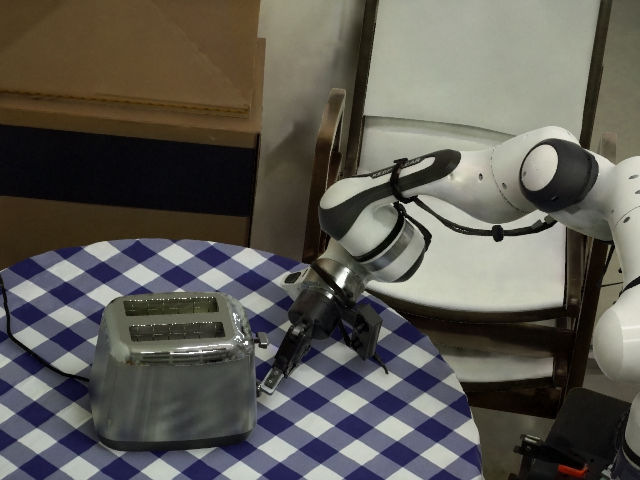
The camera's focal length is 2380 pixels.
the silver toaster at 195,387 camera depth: 3.45m
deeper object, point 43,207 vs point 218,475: point 43,207
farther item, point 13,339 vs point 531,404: point 531,404
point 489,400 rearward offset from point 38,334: 0.66m
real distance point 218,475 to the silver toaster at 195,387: 0.14m
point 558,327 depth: 4.36m
